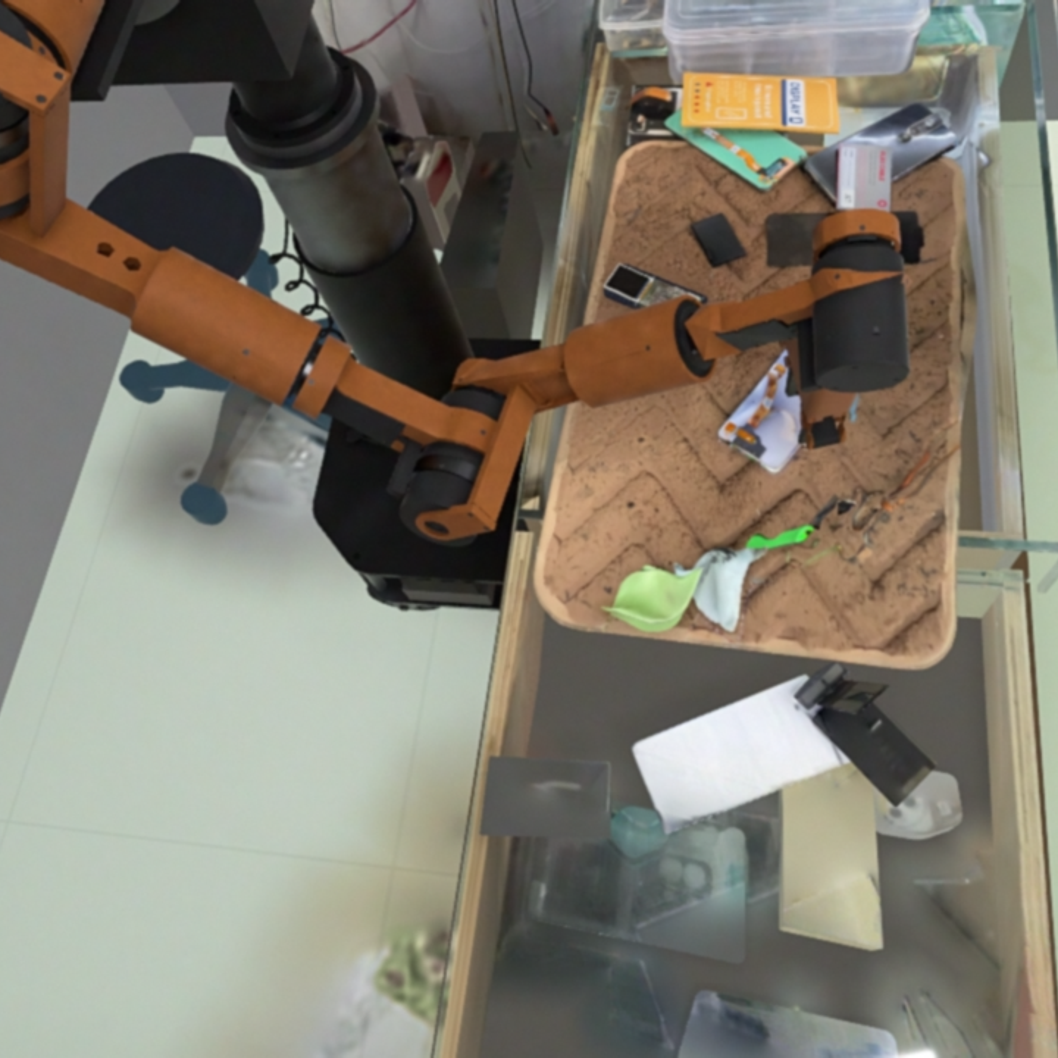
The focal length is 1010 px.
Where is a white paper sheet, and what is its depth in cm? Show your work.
Location: (748, 767)
Edge pixels: (648, 789), (813, 723)
Size in pixels = √((813 − 648)² + (789 − 723)²) = 178 px
Real size ≈ 16.3 cm
Distance = focal length × real size / size in pixels = 1010 × 16.3 / 178 = 92.5 cm
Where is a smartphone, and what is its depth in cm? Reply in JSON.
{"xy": [911, 149], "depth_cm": 115.9}
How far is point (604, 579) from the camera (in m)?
1.008
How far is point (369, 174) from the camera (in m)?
1.097
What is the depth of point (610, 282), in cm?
113.8
